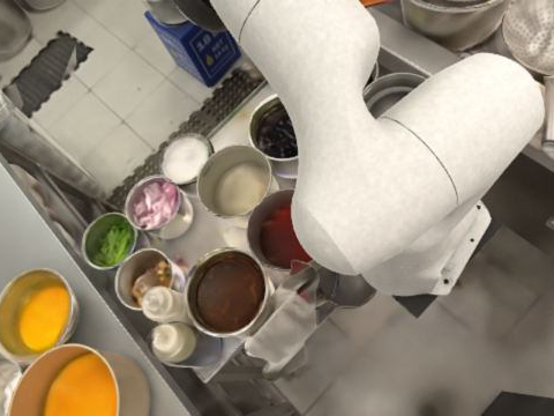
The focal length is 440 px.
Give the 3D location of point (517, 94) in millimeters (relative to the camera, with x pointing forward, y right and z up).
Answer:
(367, 200, 95)

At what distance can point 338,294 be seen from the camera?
1271mm

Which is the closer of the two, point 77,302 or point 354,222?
point 354,222

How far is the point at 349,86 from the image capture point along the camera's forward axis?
36.4 cm

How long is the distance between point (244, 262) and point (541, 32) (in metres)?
0.816

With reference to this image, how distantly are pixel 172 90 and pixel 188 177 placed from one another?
1335 millimetres

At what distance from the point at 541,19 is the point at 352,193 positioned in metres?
0.891

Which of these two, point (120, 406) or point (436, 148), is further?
point (120, 406)

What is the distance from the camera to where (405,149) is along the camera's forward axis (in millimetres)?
361

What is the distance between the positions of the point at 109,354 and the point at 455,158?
648 mm

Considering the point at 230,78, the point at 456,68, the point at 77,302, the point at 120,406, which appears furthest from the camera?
the point at 230,78

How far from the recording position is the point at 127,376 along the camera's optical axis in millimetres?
725

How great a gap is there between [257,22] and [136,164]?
173.2cm

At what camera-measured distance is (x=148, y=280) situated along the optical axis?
2.951ft

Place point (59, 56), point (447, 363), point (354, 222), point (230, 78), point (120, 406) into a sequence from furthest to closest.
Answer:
point (59, 56)
point (230, 78)
point (447, 363)
point (120, 406)
point (354, 222)

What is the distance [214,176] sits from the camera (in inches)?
36.37

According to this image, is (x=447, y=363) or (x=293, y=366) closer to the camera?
(x=293, y=366)

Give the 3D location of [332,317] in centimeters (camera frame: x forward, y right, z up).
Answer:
(158.0, 20.1, -39.3)

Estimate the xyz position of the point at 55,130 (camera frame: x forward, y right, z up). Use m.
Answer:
(2.178, -1.107, 0.390)

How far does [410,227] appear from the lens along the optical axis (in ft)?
1.209

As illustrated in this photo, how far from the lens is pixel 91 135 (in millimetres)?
2115

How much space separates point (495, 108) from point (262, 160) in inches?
22.15

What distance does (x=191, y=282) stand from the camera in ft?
2.652
